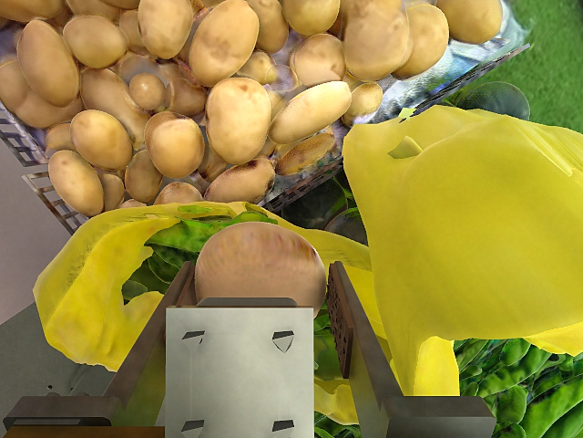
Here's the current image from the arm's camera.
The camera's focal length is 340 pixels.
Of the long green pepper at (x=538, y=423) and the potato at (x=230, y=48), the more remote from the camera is the long green pepper.
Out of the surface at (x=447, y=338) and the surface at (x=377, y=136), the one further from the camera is the surface at (x=377, y=136).
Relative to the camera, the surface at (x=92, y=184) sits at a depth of 0.438 m.
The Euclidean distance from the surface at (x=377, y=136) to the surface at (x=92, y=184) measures 0.372 m.
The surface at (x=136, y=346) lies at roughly 0.111 m from the camera.
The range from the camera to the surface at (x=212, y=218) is 0.422 m.
